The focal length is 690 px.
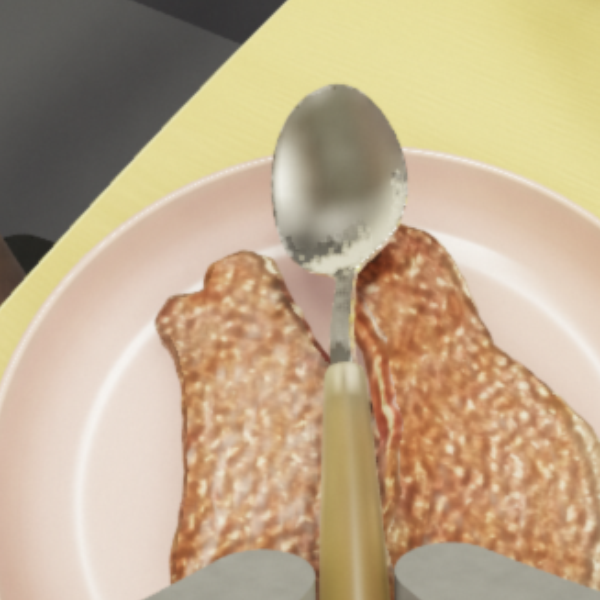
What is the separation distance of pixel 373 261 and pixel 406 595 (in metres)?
0.11

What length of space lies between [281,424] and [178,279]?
0.206 feet

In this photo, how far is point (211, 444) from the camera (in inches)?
7.59

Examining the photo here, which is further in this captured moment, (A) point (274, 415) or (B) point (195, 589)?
(A) point (274, 415)

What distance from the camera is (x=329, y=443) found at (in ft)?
0.45

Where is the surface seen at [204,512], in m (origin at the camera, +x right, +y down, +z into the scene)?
(-0.025, 0.059, 0.183)

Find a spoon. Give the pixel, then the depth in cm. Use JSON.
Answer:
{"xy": [316, 145], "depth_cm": 19.0}

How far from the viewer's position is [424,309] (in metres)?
0.20

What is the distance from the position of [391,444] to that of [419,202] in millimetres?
89

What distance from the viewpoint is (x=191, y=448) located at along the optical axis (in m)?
0.19

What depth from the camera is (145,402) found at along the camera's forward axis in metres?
0.21

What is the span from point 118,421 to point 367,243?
0.316 feet

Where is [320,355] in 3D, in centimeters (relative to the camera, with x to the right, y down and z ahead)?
(0.6, 1.6, 20.7)

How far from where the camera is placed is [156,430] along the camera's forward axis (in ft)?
0.68

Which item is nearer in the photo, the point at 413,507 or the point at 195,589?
the point at 195,589

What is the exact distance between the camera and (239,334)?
20.9cm

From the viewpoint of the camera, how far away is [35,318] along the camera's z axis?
19.2 cm
